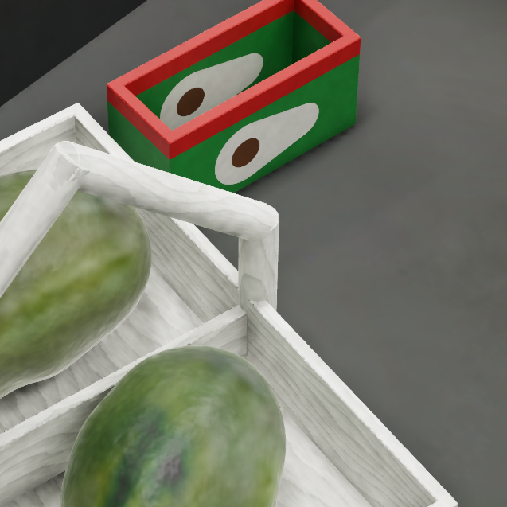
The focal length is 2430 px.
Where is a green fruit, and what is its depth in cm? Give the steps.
Pixel: (198, 471)
Endpoints: (64, 474), (282, 474)
Apparent size = 282 - 64 = 218 px
Actual size ~ 5.8 cm
Distance = focal length * actual size / apparent size = 2430 * 5.8 / 218 = 64.7 cm
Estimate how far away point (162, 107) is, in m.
0.757
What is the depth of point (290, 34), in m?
0.774
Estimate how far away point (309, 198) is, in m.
0.757
